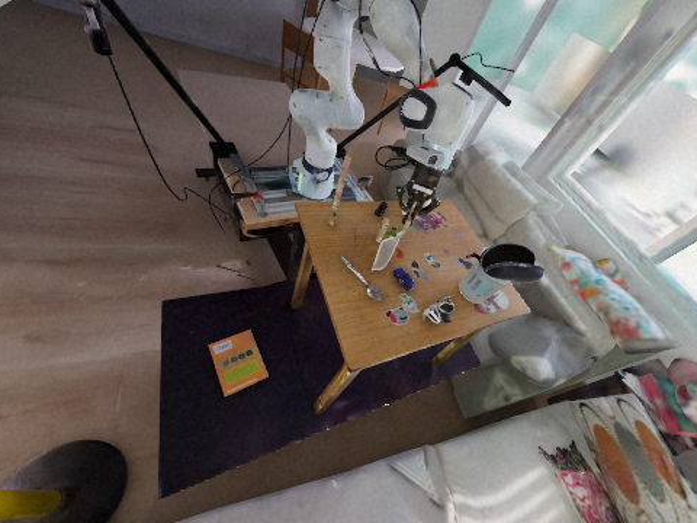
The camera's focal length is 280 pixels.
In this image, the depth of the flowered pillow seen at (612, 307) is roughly 1272 millimetres.
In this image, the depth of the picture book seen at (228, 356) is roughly 1053 millimetres.
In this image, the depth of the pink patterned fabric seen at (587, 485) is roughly 974 millimetres.
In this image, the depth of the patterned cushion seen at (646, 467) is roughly 903 millimetres.
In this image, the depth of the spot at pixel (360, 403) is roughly 1045 millimetres.
